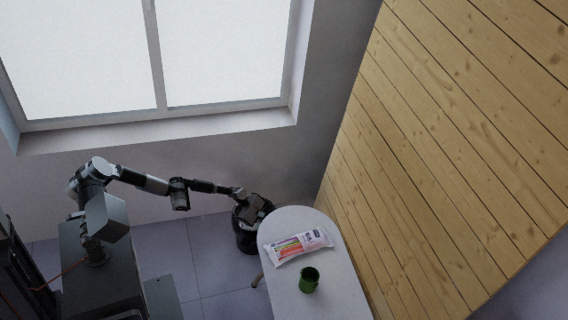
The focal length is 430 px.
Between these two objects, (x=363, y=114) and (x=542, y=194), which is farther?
(x=363, y=114)

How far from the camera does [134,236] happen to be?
239.5 cm

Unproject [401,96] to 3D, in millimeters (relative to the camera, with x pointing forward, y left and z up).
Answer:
(1482, -403, 218)

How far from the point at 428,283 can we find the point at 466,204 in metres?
0.356

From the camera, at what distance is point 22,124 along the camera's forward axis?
1965 millimetres

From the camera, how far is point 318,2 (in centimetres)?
173.6

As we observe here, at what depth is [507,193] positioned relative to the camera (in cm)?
110.1

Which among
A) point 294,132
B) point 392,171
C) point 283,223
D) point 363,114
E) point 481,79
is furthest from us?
point 294,132

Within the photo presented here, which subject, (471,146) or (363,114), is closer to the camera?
(471,146)

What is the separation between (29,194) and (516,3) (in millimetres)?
2115

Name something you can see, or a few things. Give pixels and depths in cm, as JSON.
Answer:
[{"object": "green cup", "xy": [307, 284], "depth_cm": 174.8}]

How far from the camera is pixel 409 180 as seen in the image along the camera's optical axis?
59.10 inches

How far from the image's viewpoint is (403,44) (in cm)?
143.6

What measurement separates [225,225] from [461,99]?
1.634m

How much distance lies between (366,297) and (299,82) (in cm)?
101.7

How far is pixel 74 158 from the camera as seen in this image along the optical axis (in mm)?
1980

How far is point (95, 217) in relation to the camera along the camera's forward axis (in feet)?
3.469

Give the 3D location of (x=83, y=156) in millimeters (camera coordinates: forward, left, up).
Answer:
(1984, 919, 18)
